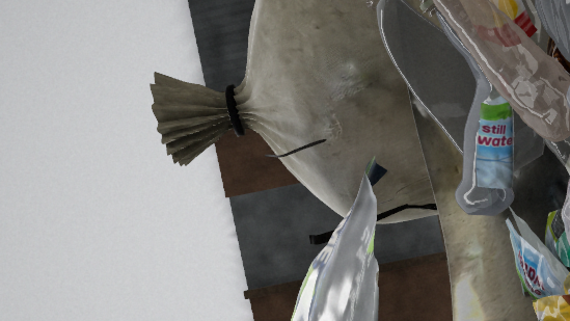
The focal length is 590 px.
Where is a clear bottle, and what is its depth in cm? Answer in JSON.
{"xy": [527, 79], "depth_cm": 41.9}
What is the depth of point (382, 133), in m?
0.691
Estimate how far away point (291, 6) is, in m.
0.638
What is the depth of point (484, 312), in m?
0.533
